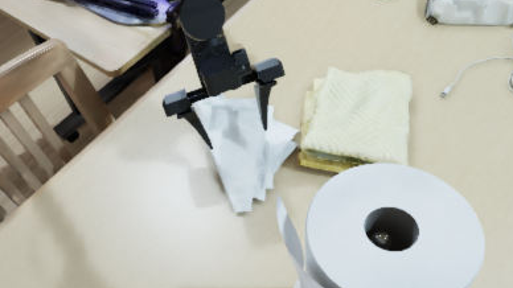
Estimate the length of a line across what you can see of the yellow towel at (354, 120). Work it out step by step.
Physical size ≈ 17.7 cm
Edge pixels: (300, 117), (408, 123)
Size in pixels = √((408 - 300)² + (123 - 117)²) = 108 px
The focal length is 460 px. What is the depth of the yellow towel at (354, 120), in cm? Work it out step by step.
Distance = focal length × physical size / size in pixels = 460 × 17.7 / 108 = 75.4 cm
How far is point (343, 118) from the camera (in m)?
0.759
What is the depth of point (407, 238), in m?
0.395
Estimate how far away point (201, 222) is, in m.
0.733
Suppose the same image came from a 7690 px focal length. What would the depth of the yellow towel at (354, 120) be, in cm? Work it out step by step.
Distance = focal length × physical size / size in pixels = 7690 × 17.7 / 108 = 1260.3 cm
